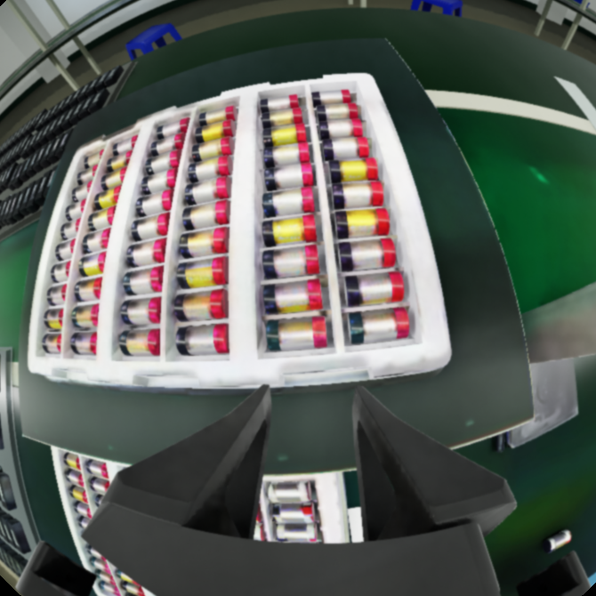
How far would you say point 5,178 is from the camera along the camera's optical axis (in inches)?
15.39

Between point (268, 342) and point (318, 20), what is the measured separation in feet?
2.173

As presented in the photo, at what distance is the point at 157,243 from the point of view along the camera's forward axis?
0.186m

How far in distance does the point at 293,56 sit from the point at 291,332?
330 mm

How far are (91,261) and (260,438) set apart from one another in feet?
0.661

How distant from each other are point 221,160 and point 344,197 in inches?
3.97

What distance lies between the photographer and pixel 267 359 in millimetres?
155

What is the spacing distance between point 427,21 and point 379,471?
0.791m

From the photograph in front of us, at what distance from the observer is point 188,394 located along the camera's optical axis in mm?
177

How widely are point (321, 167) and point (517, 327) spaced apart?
0.180 m

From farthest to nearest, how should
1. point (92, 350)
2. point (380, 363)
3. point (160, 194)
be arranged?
point (160, 194)
point (92, 350)
point (380, 363)

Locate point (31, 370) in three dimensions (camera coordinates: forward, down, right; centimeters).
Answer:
(17.5, 6.8, -24.4)

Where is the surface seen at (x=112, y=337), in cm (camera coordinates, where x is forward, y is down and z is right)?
(17.1, 2.9, -13.1)

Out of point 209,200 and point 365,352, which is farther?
point 209,200

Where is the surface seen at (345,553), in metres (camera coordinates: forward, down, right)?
(0.031, 0.039, 0.007)

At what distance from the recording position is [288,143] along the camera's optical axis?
204mm

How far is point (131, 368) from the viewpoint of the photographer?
0.535 ft

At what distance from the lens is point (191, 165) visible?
0.201m

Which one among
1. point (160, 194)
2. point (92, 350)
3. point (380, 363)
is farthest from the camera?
point (160, 194)

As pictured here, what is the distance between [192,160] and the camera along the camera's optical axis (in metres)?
0.215

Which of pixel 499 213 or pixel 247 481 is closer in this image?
pixel 247 481

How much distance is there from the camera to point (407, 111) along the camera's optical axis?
21.8cm
